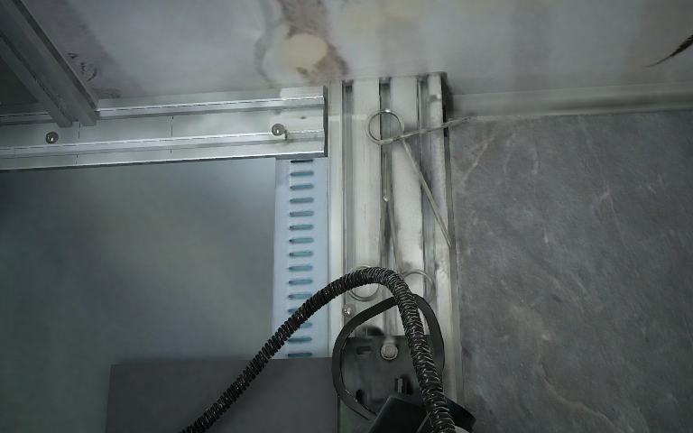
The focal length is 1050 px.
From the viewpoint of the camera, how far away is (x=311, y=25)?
0.767 m

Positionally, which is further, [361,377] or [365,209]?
[365,209]

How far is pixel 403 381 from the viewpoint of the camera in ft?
2.270

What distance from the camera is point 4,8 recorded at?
2.253 ft

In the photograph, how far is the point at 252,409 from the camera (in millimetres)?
725

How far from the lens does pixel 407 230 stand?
780mm

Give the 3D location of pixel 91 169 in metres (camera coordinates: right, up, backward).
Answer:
(-0.201, 0.037, -0.825)

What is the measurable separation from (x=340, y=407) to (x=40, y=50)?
1.069 ft

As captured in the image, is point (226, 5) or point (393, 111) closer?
point (226, 5)

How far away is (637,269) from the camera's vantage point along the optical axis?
29.58 inches

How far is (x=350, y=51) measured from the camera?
80.0 cm

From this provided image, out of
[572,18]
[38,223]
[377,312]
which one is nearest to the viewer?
[377,312]

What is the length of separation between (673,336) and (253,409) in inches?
11.69

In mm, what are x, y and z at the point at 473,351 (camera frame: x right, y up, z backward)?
(90, -96, -741)

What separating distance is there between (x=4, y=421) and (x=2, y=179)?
0.195 m

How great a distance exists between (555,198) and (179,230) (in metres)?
0.284

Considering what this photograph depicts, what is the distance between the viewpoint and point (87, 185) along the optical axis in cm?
82.0

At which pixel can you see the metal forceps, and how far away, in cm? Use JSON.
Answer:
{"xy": [386, 179], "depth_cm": 79.5}
